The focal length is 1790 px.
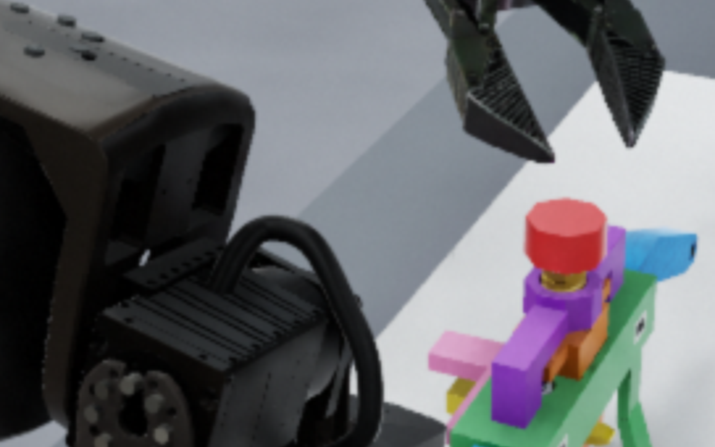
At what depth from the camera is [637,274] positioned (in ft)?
2.901

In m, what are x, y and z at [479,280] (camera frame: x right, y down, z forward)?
(0.073, 0.034, 1.080)

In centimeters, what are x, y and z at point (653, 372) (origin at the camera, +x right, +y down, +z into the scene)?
(16.3, 8.2, 99.1)

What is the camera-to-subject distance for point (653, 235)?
93.0cm

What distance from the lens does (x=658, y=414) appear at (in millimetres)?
957

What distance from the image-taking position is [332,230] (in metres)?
2.715

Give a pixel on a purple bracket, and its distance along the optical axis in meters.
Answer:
(579,308), 0.801 meters

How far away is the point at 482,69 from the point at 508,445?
0.195 metres

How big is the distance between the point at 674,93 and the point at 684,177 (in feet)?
0.426

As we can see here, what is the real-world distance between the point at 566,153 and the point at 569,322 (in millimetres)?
430

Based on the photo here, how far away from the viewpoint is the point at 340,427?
0.564 metres

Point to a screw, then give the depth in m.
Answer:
(574, 235), 0.781 m

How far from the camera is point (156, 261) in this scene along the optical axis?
1.700 ft

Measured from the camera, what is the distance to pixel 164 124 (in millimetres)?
498

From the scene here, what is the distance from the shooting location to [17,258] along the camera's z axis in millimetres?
517
